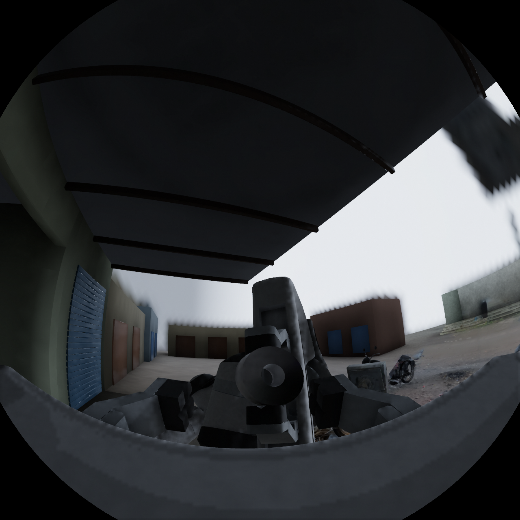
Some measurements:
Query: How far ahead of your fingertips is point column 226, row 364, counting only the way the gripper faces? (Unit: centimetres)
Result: 20 centimetres.
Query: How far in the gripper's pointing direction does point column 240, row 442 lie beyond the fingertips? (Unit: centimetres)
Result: 13 centimetres.
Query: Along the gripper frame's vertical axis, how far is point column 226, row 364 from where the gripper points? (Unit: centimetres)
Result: 7 centimetres down.
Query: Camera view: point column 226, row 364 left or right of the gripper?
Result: Left.
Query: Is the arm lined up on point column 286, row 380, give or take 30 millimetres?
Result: Yes.
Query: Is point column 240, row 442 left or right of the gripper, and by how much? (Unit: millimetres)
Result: 16 millimetres left.
